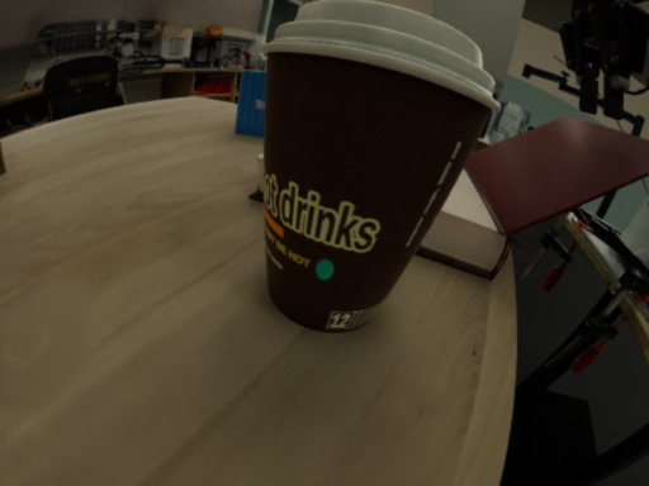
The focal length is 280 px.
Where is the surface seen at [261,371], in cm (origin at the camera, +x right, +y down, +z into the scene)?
(-2.4, 5.0, 10.0)

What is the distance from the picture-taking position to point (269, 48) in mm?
66

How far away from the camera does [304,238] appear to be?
0.093m

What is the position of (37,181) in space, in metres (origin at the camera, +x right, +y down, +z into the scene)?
(-0.289, -0.062, 0.173)

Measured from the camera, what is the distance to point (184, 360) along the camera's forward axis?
95 mm

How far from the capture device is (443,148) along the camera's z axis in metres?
0.070

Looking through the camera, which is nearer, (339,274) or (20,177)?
(339,274)

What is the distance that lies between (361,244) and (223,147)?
0.283 m

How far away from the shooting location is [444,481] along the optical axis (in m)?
0.069

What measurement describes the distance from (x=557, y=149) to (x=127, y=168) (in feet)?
1.421

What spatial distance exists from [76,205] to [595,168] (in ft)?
1.344

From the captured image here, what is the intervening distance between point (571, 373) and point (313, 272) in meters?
1.984

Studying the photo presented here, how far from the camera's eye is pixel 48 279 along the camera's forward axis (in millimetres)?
100

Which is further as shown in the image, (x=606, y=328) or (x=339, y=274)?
(x=606, y=328)

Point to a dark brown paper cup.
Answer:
[350, 203]

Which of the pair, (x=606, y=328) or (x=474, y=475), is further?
(x=606, y=328)

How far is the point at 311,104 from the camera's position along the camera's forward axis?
67 millimetres

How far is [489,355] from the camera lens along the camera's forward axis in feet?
0.408
